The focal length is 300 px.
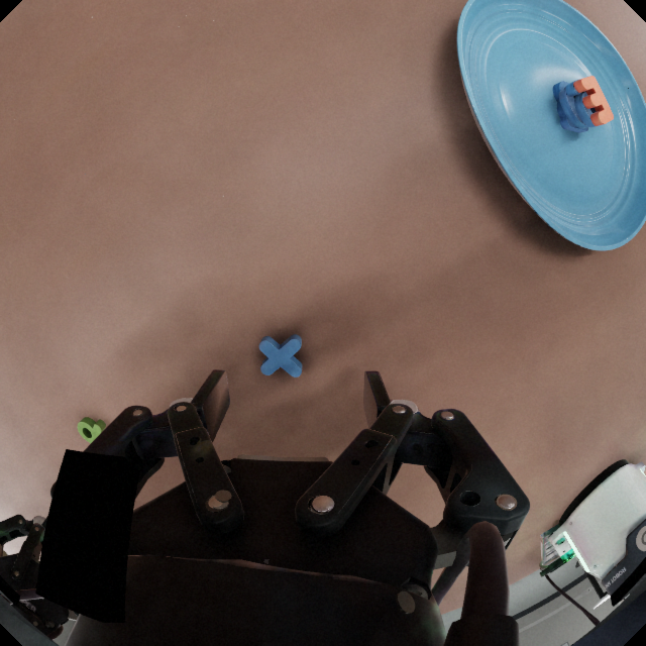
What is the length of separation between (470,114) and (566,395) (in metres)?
0.234

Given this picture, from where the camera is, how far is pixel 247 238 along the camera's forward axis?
16.1cm

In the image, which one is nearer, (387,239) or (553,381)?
(387,239)

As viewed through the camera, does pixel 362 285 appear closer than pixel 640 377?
Yes

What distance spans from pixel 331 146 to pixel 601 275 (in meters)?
0.225

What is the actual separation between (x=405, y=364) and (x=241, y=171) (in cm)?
15.1

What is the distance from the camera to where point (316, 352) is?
0.182m

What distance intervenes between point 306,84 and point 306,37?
3.6 cm

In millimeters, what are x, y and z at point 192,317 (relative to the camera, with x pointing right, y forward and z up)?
(-80, 174, 3)

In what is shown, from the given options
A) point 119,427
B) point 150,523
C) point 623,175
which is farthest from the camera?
point 623,175

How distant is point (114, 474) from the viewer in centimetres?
1.4

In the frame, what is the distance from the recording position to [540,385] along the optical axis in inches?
7.68

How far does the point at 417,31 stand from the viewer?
120mm

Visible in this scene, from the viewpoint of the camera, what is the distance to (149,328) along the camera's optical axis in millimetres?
176

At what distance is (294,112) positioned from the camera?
0.457ft

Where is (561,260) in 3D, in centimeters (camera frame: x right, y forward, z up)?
(16.9, 16.5, 4.4)

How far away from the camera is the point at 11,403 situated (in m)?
0.199
